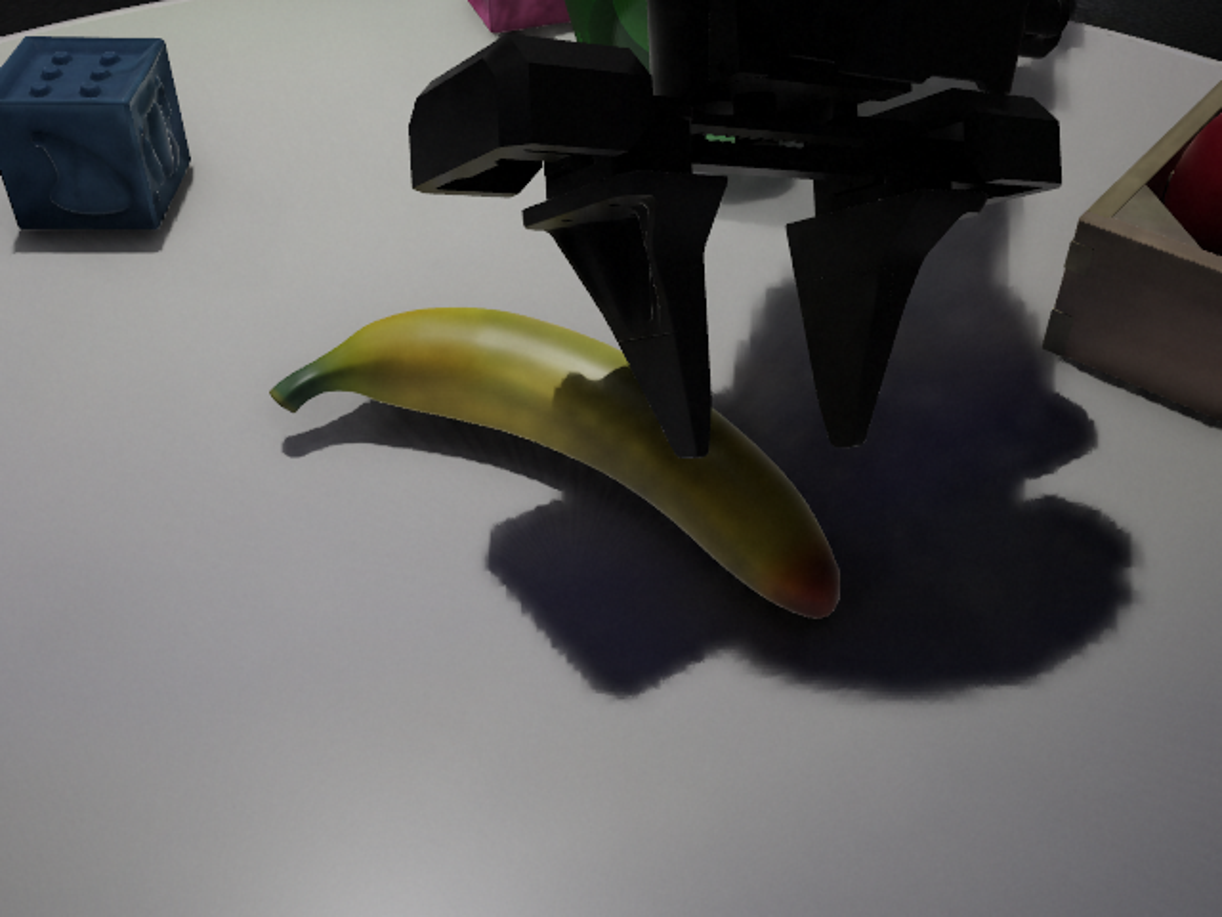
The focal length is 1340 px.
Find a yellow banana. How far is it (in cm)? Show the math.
Position in the image: (440, 352)
Endpoints: (349, 338), (820, 526)
Size in pixels = sqrt((820 - 349)**2 + (526 - 338)**2) = 507 px
Physical size ~ 15.7 cm
Distance = focal length * physical size / size in pixels = 1340 * 15.7 / 507 = 41.5 cm
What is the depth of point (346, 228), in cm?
51.9
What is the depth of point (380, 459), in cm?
42.0
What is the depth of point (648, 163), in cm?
33.0
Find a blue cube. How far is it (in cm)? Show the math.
Position in the image: (105, 104)
Endpoints: (95, 36), (95, 228)
Size in pixels = 228 - 36 = 192 px
Physical size ~ 7.5 cm
Distance = focal length * physical size / size in pixels = 1340 * 7.5 / 192 = 52.3 cm
